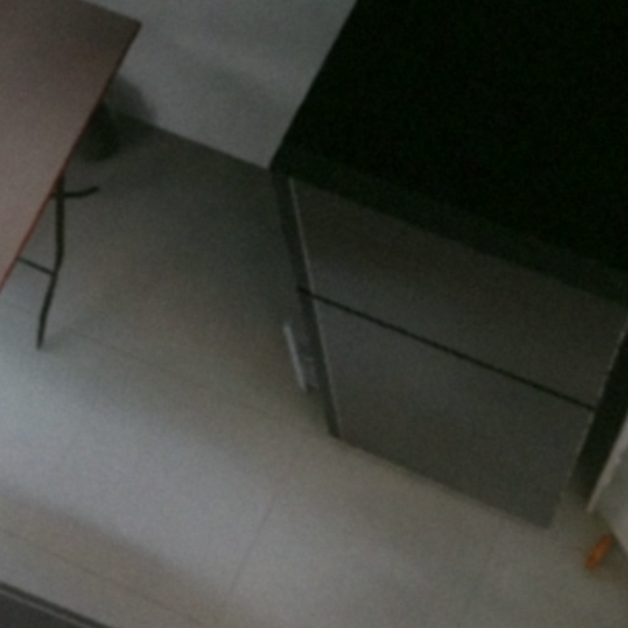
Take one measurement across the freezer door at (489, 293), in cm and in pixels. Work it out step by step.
Real size ≈ 65.3 cm
Edge pixels: (278, 212), (619, 343)
Size in pixels = √((619 - 278)² + (343 - 212)²) = 365 px
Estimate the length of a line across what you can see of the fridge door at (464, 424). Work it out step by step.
Real size ≈ 65.2 cm
Edge pixels: (313, 364), (571, 467)
Size in pixels = √((571 - 313)² + (467 - 364)²) = 278 px
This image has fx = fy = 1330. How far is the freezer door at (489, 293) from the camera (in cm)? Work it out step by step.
Distance = focal length × real size / size in pixels = 1330 × 65.3 / 365 = 237.9 cm
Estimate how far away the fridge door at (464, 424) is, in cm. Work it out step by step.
Distance = focal length × real size / size in pixels = 1330 × 65.2 / 278 = 311.9 cm
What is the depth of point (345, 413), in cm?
344.5
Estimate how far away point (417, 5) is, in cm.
238.2
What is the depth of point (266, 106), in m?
3.733
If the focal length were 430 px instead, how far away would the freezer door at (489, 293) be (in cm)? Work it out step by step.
Distance = focal length × real size / size in pixels = 430 × 65.3 / 365 = 76.9 cm
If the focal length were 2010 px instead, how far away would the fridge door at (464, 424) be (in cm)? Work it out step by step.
Distance = focal length × real size / size in pixels = 2010 × 65.2 / 278 = 471.4 cm
